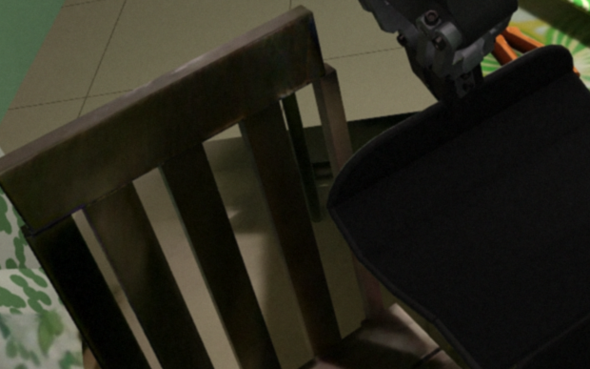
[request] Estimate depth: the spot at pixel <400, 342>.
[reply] 33.9 in
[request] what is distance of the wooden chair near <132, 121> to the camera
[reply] 22.4 in
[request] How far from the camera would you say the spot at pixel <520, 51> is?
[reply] 26.3 in
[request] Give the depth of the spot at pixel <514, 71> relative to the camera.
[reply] 15.1 in
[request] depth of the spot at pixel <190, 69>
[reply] 22.9 in
